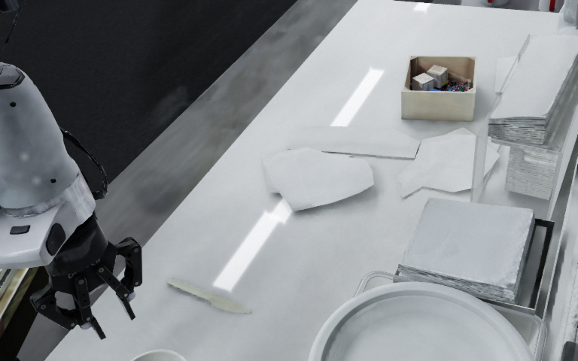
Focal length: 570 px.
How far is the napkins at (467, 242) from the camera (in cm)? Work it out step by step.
Real span ≈ 13.2 cm
Edges: (414, 229), (528, 258)
Apparent span = √((528 - 414)² + (258 - 229)²) = 118 px
Depth = focal length · real span / apparent span = 570 · 13.2 / 118 = 63.8 cm
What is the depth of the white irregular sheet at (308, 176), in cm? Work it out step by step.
Real span ≈ 17.6 cm
Edges: (267, 184), (369, 165)
Apparent span = √((369 - 267)² + (184 - 165)²) = 104 px
Depth = focal length · real span / apparent span = 570 · 17.6 / 104 = 96.5 cm
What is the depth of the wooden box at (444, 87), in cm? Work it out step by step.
Real span ≈ 13.0 cm
Edges: (401, 86), (475, 89)
Apparent span = √((475 - 401)² + (89 - 86)²) = 74 px
Depth = focal length · real span / apparent span = 570 · 13.0 / 74 = 100.1 cm
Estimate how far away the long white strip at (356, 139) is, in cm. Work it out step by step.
Real span ≈ 23.9 cm
Edges: (292, 135), (419, 144)
Apparent span = √((419 - 292)² + (144 - 135)²) = 127 px
Depth = focal length · real span / apparent span = 570 · 23.9 / 127 = 107.3 cm
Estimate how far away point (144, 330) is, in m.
0.800
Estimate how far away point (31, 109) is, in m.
0.546
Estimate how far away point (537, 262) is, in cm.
65.5
